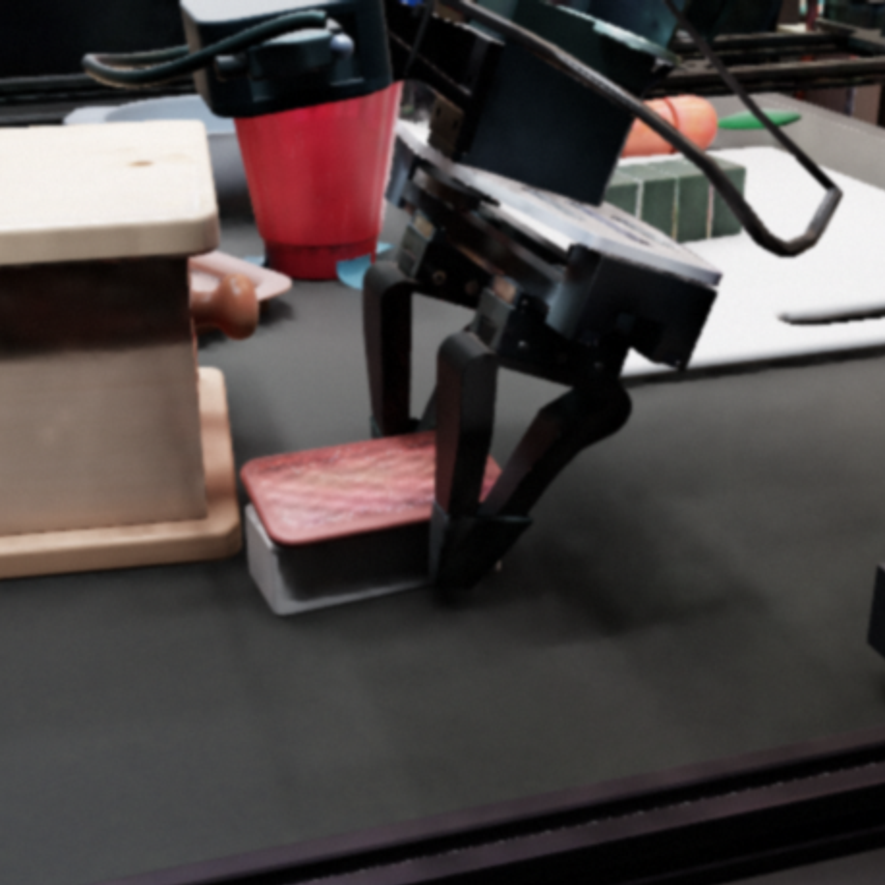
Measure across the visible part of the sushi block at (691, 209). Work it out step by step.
Physical size ≈ 4.6 cm
Endpoints: (671, 160), (703, 239)
Apparent size = √((703 - 671)² + (239 - 160)²) = 85 px
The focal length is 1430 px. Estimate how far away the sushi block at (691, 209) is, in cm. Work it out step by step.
Distance = focal length × physical size / apparent size = 1430 × 4.6 / 85 = 77.4 cm
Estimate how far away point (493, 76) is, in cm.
37.5
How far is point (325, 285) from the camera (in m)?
0.715
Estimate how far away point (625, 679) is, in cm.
38.6
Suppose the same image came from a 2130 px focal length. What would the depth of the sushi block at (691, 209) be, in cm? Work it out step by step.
Distance = focal length × physical size / apparent size = 2130 × 4.6 / 85 = 115.3 cm
